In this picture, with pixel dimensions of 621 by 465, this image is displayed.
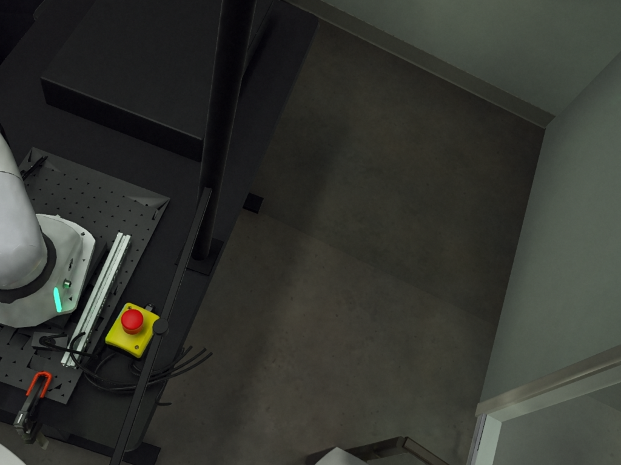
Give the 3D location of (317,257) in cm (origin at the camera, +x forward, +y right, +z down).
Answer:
(225.5, 2.6, 9.4)

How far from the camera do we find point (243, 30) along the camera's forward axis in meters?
0.677

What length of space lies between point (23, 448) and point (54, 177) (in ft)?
3.121

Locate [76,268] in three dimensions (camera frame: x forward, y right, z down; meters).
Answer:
(1.113, -0.434, 0.067)

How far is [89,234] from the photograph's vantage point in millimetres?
1151

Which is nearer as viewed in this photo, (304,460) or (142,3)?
(142,3)

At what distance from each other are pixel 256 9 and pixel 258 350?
110.9cm

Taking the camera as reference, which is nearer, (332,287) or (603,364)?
(603,364)

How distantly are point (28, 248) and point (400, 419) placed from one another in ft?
5.204

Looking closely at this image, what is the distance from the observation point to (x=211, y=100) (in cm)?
79.1

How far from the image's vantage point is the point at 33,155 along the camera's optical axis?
124.7 cm

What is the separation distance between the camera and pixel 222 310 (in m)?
2.074

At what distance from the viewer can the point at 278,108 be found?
1.460 metres

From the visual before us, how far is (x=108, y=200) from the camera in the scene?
4.063ft

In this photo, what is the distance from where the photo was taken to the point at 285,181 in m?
2.373

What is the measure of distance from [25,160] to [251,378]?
106.1cm

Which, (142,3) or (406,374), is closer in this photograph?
(142,3)

